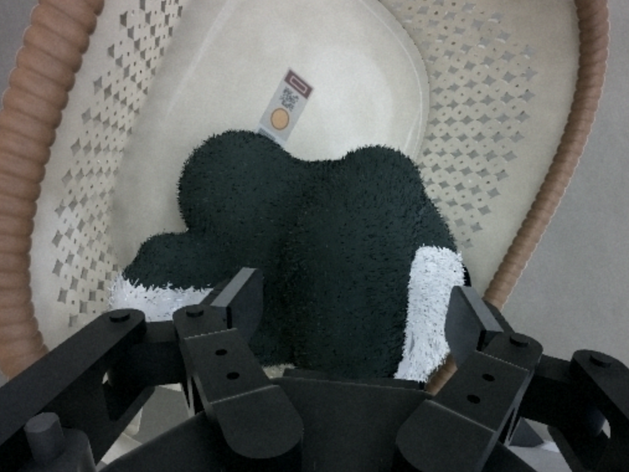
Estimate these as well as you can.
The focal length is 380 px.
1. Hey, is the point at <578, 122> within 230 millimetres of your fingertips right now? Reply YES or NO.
YES
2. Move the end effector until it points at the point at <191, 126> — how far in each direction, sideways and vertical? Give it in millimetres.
left: 99, up: 63
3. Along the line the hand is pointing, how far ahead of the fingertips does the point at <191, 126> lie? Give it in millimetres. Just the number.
98
